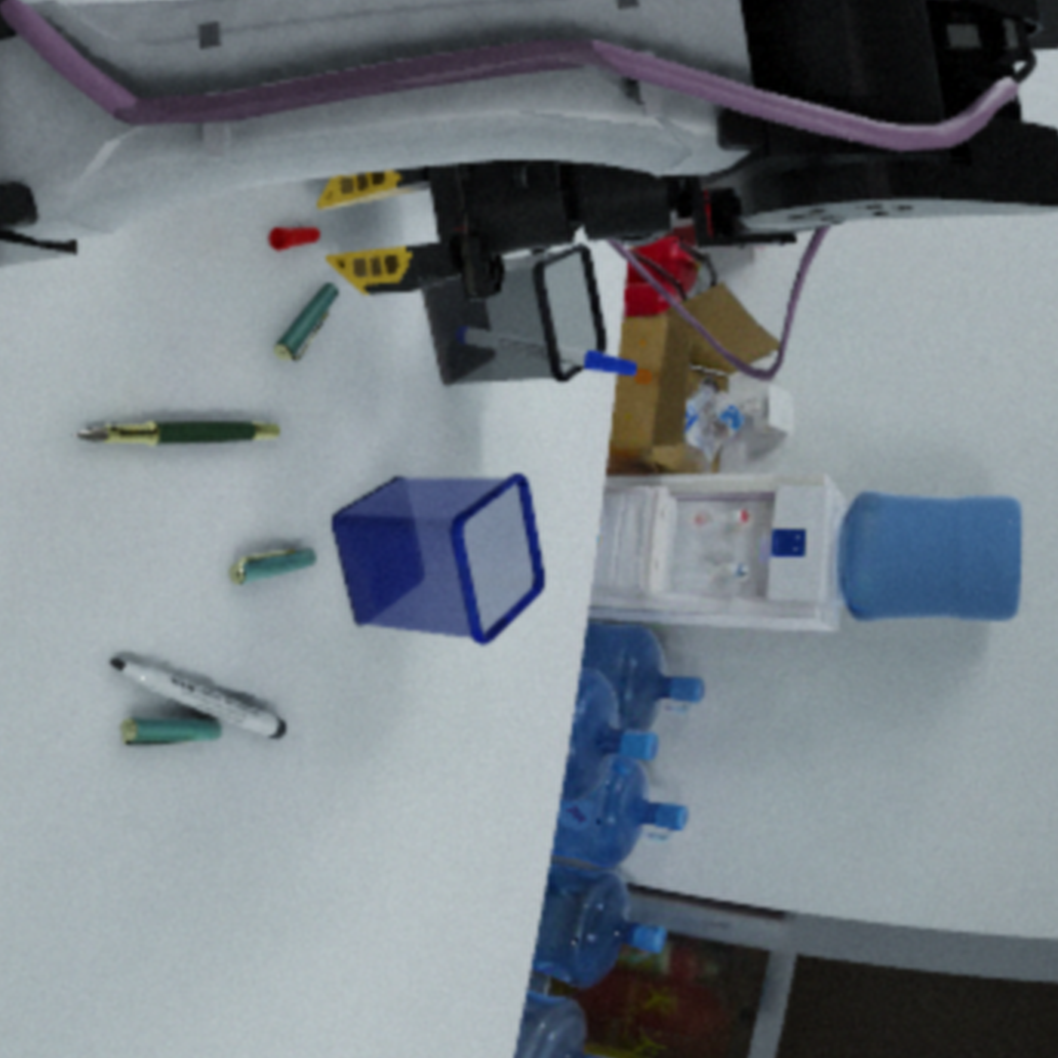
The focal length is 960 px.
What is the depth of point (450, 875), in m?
0.69
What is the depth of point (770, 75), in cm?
22.9
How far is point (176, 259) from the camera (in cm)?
48.9
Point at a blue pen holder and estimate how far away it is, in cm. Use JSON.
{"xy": [481, 585], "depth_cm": 63.0}
